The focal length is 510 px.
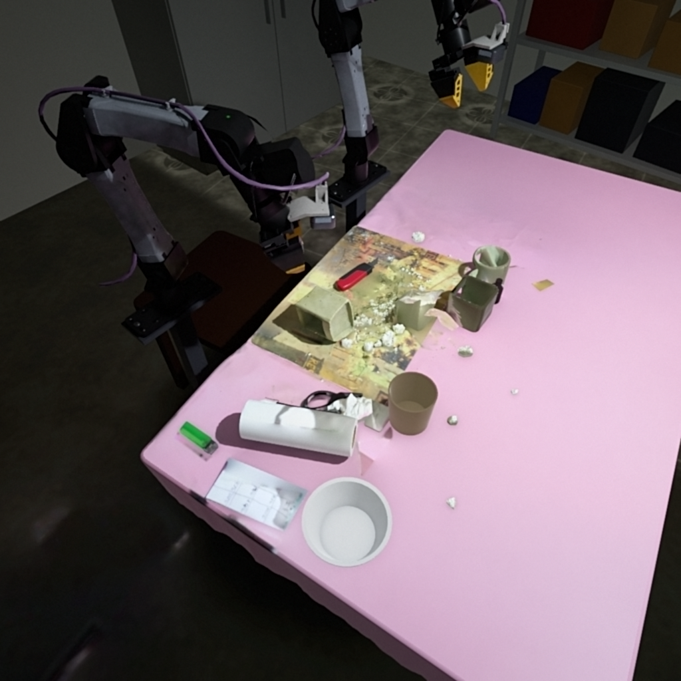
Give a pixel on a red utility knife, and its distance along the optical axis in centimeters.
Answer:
[361, 271], 115.8 centimeters

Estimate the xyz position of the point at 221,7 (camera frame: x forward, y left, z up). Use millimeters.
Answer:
(2196, 510, 1430)

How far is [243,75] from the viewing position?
8.042ft

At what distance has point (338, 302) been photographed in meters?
0.99

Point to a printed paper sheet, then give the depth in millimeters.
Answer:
(235, 489), 842 millimeters

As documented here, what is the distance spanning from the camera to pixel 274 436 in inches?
33.63

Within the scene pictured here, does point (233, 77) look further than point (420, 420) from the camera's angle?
Yes

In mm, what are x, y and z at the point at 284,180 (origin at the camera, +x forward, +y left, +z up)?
(768, 84, 240)

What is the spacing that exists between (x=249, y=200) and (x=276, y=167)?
0.08 m

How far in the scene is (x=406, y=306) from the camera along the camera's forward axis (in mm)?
1013

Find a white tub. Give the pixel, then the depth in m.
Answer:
[350,525], 0.798 m

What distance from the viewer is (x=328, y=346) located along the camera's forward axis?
103.7 cm

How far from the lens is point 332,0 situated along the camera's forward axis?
41.73 inches

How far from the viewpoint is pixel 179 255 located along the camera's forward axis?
101.1 cm

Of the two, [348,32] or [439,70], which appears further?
[348,32]

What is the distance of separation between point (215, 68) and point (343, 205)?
142.8 centimetres

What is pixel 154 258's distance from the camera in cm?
96.8

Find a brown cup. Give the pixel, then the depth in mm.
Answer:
[405, 402], 941 mm

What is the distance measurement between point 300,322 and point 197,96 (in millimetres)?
1727

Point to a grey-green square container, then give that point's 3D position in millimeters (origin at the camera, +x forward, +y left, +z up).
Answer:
(329, 322), at (975, 21, 35)

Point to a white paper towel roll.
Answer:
(292,429)

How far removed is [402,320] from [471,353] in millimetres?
159

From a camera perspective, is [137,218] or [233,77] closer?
[137,218]
